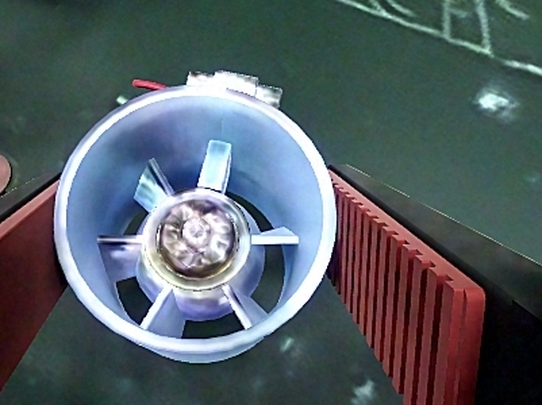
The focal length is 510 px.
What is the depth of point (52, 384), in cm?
18.2
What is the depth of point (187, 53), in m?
0.21
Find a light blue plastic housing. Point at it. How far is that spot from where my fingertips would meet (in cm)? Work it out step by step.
Where the fingertips would meet: at (197, 214), depth ≈ 12.5 cm
Light blue plastic housing: at (165, 142), depth ≈ 12.9 cm
Ahead = object depth - fingertip depth = 12.9 - 12.5 = 0.4 cm
Right of the fingertips ≈ -0.8 cm
Down from the fingertips ≈ -1.8 cm
Straight-line distance = √(ahead² + right² + down²) = √(0.4² + (-0.8)² + (-1.8)²) = 2.0 cm
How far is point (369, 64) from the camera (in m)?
0.20
